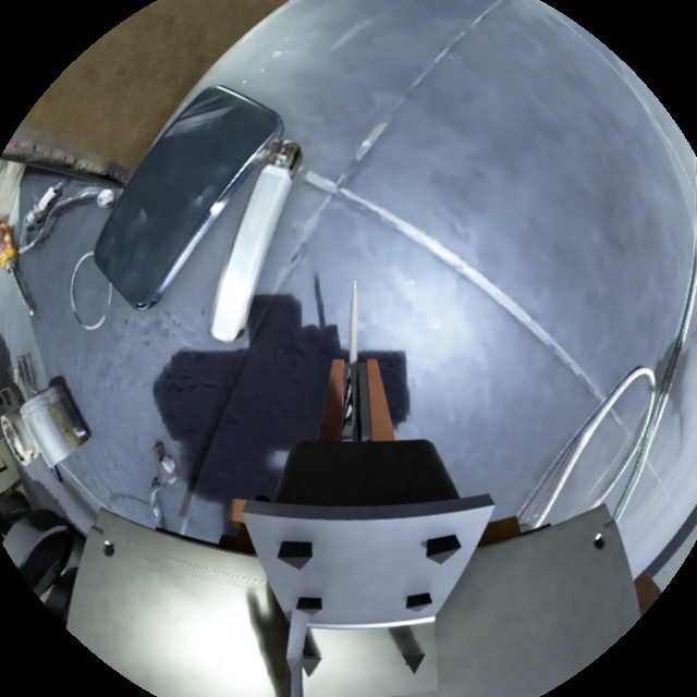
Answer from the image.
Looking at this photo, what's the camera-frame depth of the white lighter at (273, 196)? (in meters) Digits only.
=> 0.121
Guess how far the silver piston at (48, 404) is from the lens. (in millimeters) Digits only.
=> 132
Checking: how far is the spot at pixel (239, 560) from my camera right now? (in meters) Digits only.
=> 0.042
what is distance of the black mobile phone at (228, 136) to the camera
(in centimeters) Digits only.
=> 11.7
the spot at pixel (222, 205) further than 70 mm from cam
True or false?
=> True
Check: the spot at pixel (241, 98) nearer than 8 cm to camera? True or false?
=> False
